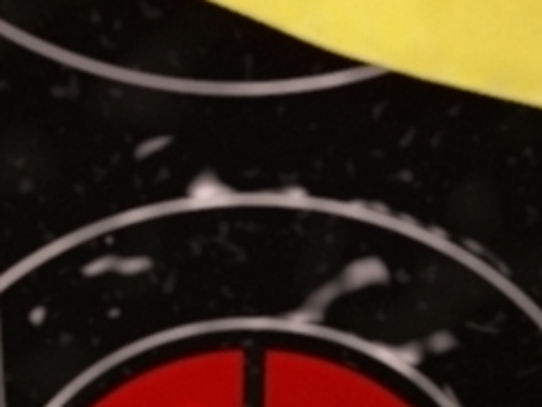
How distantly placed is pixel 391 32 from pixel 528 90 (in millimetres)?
17

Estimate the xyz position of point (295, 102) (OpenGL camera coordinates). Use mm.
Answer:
(3, 12, -167)

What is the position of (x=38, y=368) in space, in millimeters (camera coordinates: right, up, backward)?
(-28, -20, -176)

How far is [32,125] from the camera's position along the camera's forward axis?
0.167m

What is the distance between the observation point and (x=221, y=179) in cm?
16.9

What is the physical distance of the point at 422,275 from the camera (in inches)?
6.84

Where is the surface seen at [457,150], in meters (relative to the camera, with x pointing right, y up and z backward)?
(0.022, 0.006, -0.169)

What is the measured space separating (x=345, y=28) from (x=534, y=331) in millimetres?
46

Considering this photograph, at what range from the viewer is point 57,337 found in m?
0.174

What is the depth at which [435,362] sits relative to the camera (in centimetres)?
17.7

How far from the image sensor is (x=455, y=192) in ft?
0.560

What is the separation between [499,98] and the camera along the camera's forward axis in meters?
0.168

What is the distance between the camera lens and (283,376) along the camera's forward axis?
177 millimetres

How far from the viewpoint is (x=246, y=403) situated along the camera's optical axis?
17.8 centimetres
